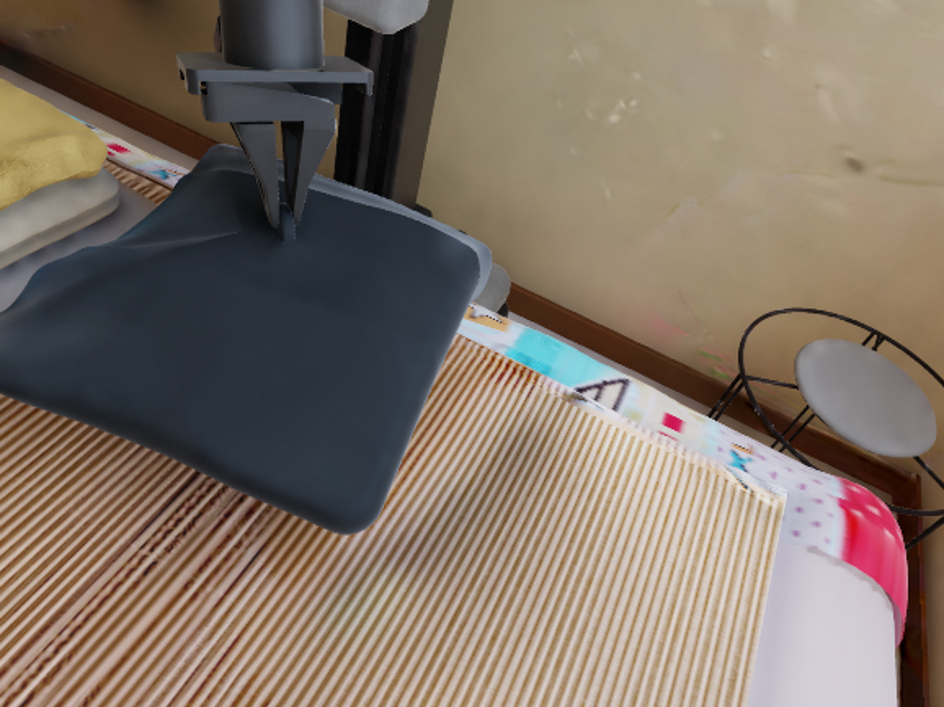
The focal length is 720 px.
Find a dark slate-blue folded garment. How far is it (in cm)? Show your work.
Location: (173, 360)
Edges: (81, 249), (429, 394)
Size in the image = √((429 − 81)² + (394 − 249)²) = 377 px
Real size ≈ 23.6 cm
Depth = focal length × real size ÷ size in the image = 720 × 23.6 ÷ 377 = 45.1 cm
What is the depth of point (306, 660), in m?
0.427
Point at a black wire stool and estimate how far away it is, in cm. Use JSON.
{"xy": [928, 531], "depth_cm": 91.3}
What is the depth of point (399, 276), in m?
0.468
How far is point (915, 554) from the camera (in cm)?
121.2
